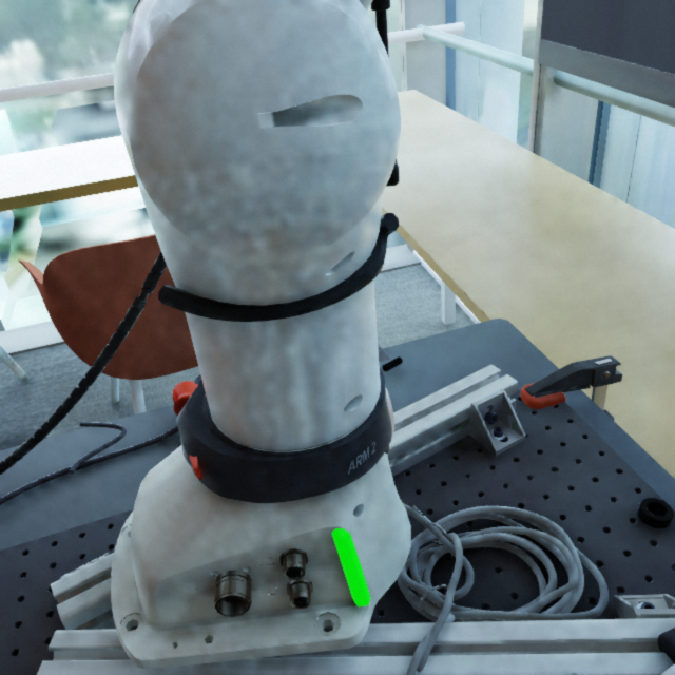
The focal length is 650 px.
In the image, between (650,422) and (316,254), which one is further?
(650,422)

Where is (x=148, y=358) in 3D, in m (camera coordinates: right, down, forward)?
(-0.468, 0.051, 1.600)

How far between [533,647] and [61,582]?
1.159 ft

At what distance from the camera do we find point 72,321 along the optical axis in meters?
1.510

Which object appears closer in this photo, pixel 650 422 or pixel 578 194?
pixel 650 422

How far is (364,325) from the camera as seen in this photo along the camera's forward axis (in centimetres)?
35.4

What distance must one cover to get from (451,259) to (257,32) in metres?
1.048

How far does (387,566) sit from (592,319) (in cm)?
69.5

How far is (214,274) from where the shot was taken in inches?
11.02

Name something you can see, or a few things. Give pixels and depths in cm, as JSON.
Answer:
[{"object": "aluminium bar", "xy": [436, 416], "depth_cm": 62.2}, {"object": "grey cable coil", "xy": [428, 609], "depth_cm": 47.6}, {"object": "black ring", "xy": [667, 520], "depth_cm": 53.3}, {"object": "metal bracket", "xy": [498, 417], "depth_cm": 65.6}]

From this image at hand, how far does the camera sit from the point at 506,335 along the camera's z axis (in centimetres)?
81.4

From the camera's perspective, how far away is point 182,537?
403 millimetres

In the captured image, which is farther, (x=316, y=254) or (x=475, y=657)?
(x=475, y=657)

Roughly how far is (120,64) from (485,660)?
40.3 centimetres

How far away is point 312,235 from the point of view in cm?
23.2

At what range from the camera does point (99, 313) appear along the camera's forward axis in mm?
1478

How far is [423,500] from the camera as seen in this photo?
1.939 ft

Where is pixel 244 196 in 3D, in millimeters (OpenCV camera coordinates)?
(-30, -46, 210)
